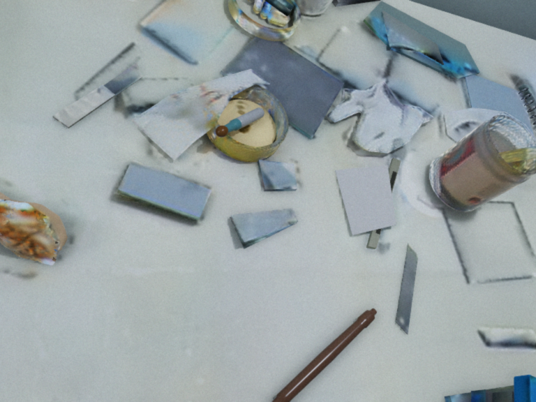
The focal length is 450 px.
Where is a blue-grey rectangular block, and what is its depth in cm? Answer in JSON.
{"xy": [174, 195], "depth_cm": 40.6}
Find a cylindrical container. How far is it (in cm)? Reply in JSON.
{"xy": [456, 183], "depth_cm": 52.5}
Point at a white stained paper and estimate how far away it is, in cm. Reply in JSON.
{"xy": [160, 125], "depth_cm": 43.1}
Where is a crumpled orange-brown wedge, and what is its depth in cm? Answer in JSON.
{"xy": [15, 219], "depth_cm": 31.3}
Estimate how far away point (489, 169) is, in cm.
48.8
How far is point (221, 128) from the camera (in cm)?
42.4
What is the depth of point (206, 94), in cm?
44.6
